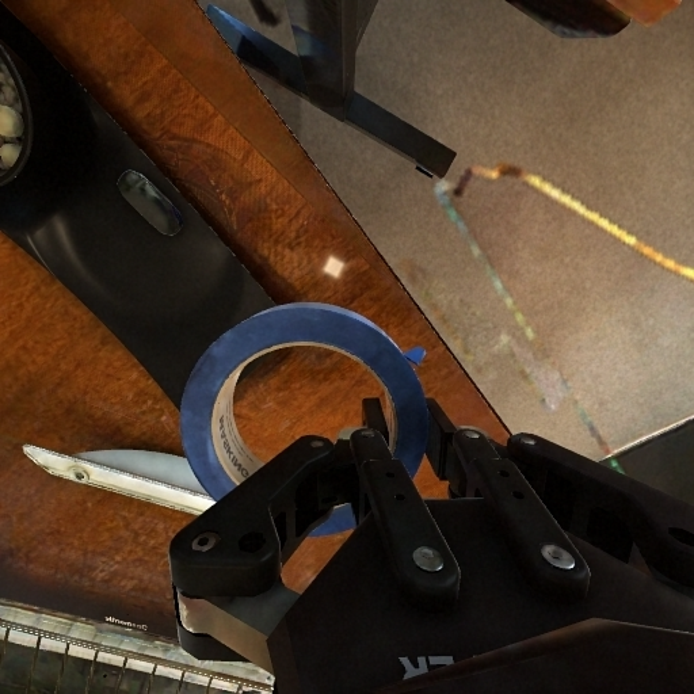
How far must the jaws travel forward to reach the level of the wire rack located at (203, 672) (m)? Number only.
0.027
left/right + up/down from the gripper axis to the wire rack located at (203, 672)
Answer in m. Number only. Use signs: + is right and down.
(-0.124, 0.203)
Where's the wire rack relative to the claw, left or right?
left
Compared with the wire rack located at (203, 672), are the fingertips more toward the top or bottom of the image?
top
